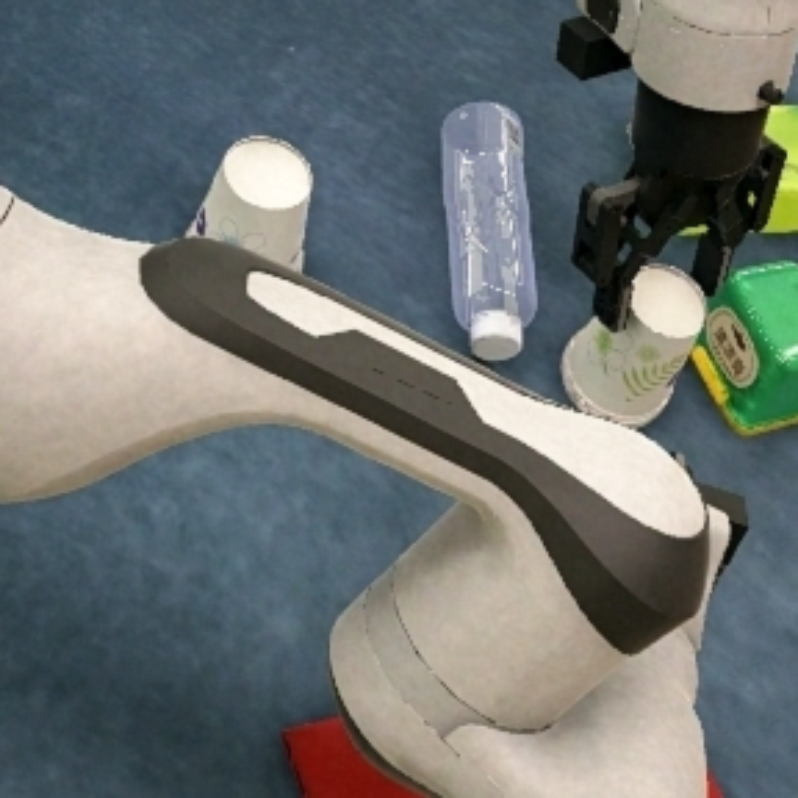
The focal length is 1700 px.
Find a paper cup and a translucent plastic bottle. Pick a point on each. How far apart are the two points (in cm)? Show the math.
Paper cup: at (658, 314), depth ≈ 103.5 cm
Translucent plastic bottle: at (475, 151), depth ≈ 110.8 cm
Gap in the image plane ≈ 15.9 cm
Depth gap = 110.8 − 103.5 = 7.3 cm
Straight-line distance = √(gap in the image plane² + depth gap²) = √(15.9² + 7.3²) = 17.5 cm
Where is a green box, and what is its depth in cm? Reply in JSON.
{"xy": [779, 353], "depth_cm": 107.9}
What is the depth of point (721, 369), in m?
1.124
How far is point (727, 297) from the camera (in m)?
1.103
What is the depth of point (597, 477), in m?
0.659
